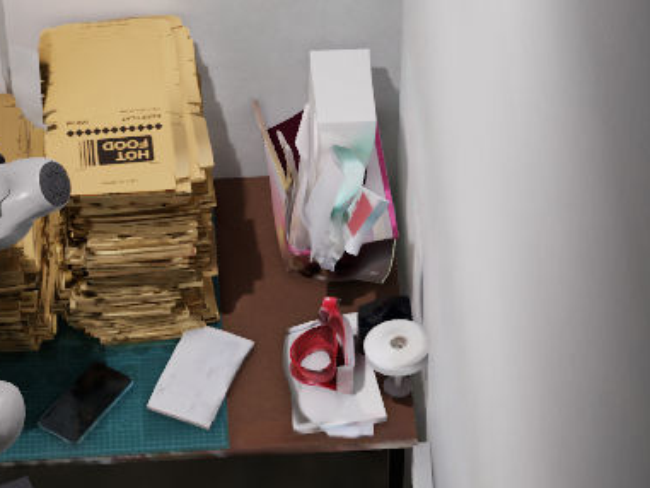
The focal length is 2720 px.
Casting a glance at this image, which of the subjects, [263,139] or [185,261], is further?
[263,139]

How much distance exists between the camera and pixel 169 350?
4.544 m

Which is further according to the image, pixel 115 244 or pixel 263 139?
pixel 263 139

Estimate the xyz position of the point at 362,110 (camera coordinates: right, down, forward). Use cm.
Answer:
(6.2, -22.0, 446.3)

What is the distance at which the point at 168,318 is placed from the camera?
14.852ft

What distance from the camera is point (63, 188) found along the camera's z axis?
404.1 centimetres

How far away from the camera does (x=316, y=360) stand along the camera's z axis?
14.727ft

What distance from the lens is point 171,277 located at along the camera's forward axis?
14.588 feet

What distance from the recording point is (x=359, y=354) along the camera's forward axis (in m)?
4.506

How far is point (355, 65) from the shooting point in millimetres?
4538

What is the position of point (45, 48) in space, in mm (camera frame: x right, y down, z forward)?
(-459, -320, 4457)

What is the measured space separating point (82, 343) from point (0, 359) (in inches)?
5.46

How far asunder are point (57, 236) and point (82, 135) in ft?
1.041

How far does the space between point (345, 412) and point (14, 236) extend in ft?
2.323

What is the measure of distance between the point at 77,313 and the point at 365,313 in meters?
0.476

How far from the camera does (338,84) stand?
14.790 feet
